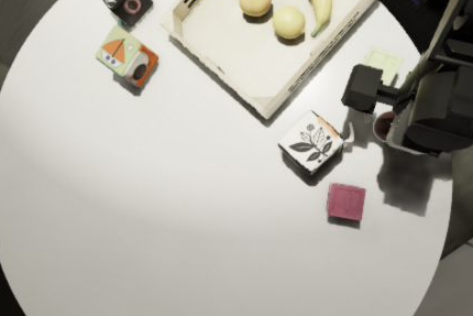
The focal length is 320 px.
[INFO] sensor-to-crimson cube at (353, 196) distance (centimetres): 51.3
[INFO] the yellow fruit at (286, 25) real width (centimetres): 5.9
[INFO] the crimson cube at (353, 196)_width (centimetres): 5.6
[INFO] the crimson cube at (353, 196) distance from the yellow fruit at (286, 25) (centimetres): 31.2
